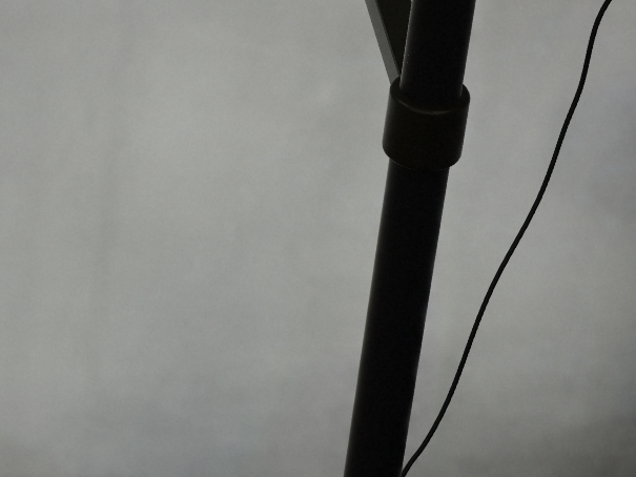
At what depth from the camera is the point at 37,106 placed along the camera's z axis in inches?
91.32

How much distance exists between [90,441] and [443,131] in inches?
32.29

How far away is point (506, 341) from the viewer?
2.534 metres

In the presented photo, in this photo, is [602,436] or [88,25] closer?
[88,25]

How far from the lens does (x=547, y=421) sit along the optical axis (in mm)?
2591

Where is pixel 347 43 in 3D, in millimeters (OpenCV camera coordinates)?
(22, -144, 2339)

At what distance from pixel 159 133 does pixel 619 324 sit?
0.435 meters

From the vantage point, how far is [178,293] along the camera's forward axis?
2.443 metres

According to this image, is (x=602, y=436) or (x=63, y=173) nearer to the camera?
(x=63, y=173)

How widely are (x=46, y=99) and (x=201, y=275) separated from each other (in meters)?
0.208

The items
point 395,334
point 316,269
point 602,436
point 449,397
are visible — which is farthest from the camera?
point 602,436

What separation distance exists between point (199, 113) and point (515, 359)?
1.211 ft

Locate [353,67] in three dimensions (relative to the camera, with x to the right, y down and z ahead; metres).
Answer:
(0.027, -0.127, 2.352)

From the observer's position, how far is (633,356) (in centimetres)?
256.8

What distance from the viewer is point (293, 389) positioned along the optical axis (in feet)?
8.269

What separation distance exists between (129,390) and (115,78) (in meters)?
0.293

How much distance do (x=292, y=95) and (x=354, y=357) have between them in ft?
0.855

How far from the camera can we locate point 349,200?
7.947 feet

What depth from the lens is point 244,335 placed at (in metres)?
2.480

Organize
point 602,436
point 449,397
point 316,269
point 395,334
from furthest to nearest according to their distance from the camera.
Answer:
point 602,436, point 316,269, point 449,397, point 395,334

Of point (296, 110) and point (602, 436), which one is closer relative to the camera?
point (296, 110)

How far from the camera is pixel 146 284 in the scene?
2.432 meters

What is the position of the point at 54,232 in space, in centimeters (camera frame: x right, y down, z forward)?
(-19.9, -0.4, 238.8)
